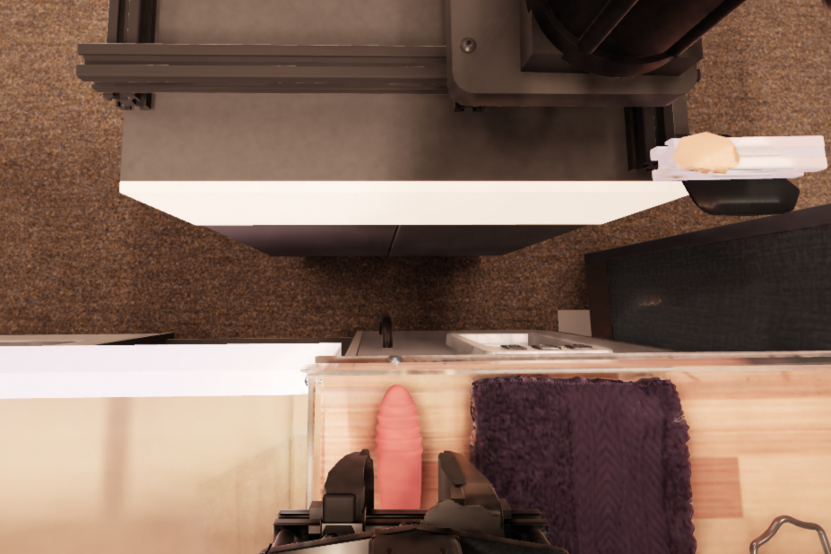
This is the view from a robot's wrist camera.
**Question:** Work out how far the spoon is from the camera's viewpoint.
**Answer:** 20.2 centimetres

**Question:** How far does pixel (31, 529) sit from the gripper fingertips?
**Answer:** 29.3 centimetres

**Question:** What's the z-distance of pixel (22, 479) from the camera?
**Answer:** 29.7 centimetres

**Question:** Compared with the jaws, is pixel (489, 248) on the left or the right?
**Answer:** Right

